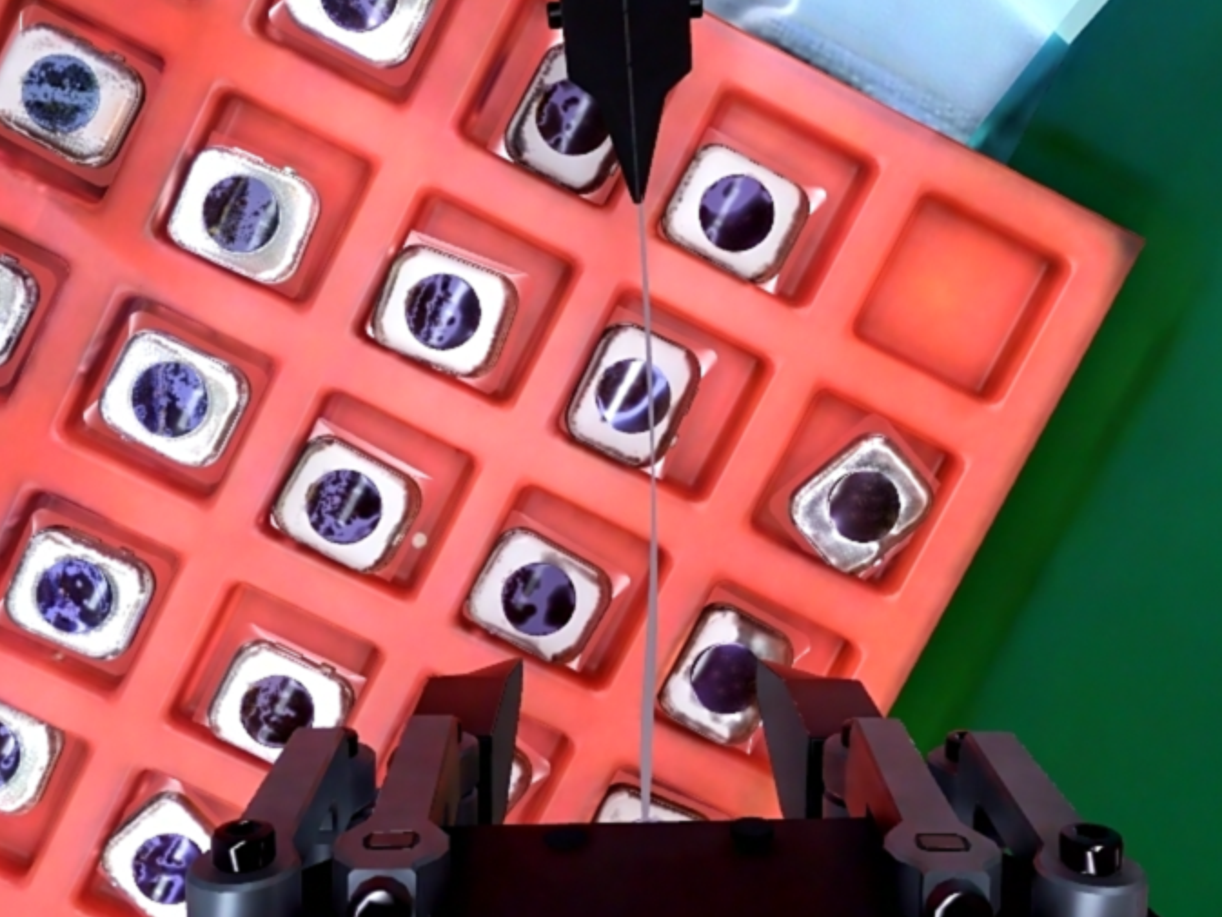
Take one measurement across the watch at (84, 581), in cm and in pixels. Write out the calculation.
True span ≈ 4.4 cm
Opposite edges: (55, 649), (105, 535)
Span in the image = √((105 - 55)² + (649 - 535)²) = 124 px
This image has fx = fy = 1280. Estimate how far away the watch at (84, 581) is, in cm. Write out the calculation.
Depth = focal length · true span / span in the image = 1280 · 4.4 / 124 = 45.4 cm
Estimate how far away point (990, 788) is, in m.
0.140
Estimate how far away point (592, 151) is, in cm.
43.3
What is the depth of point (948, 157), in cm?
43.3
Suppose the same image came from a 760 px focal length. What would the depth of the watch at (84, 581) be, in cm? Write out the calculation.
Depth = focal length · true span / span in the image = 760 · 4.4 / 124 = 27.0 cm
